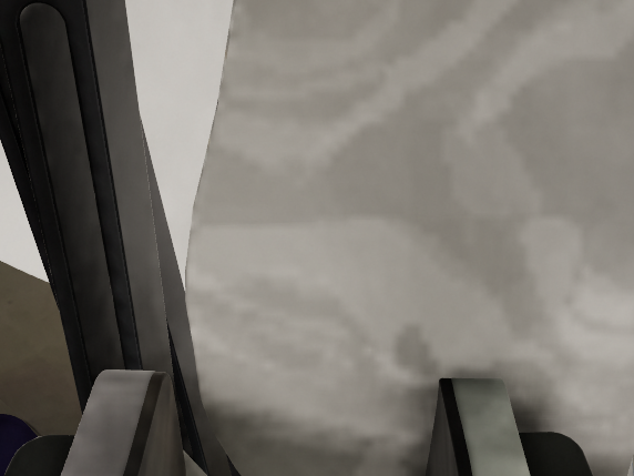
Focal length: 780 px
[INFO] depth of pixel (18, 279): 52.8 in
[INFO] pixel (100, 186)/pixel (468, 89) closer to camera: pixel (468, 89)
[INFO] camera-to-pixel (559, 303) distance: 2.8 in
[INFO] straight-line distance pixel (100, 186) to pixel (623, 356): 4.2 in
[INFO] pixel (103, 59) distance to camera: 5.6 in
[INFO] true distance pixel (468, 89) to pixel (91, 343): 5.3 in
